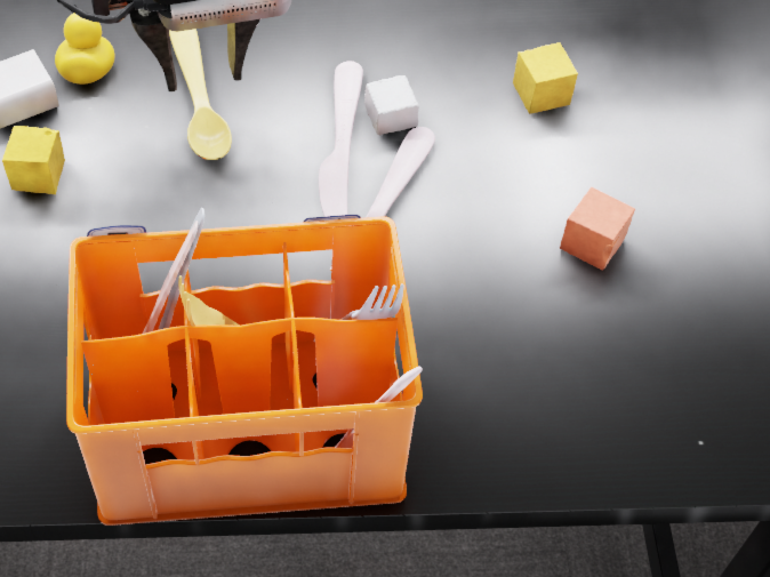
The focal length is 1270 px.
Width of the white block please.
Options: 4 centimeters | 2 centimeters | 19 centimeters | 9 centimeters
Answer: 4 centimeters
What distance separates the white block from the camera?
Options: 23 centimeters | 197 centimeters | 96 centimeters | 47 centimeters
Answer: 96 centimeters
